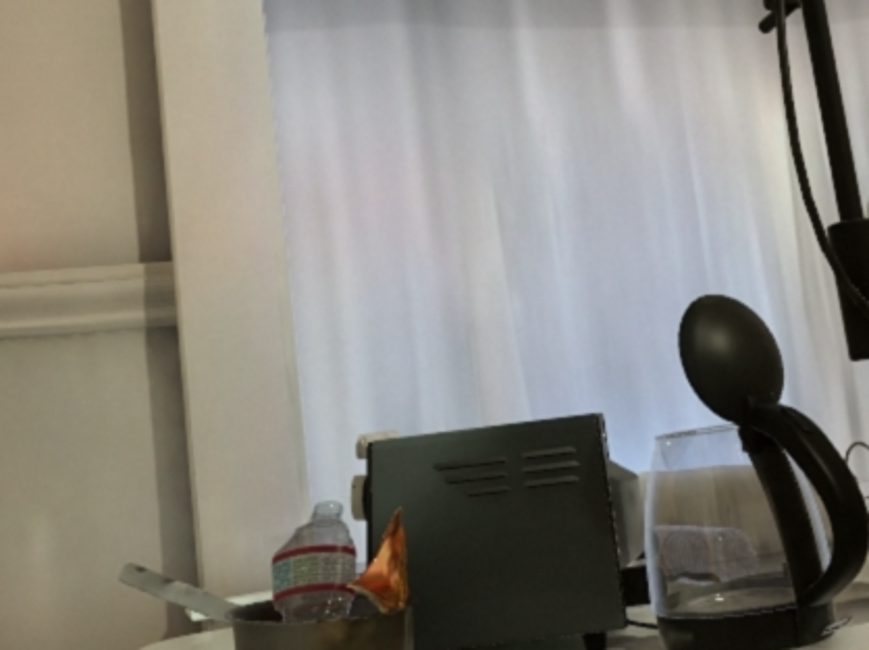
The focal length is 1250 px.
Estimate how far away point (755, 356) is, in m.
1.045
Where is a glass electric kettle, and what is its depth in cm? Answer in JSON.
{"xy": [718, 543], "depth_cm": 100.1}
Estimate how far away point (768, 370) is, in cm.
105.0
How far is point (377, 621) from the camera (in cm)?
93.1
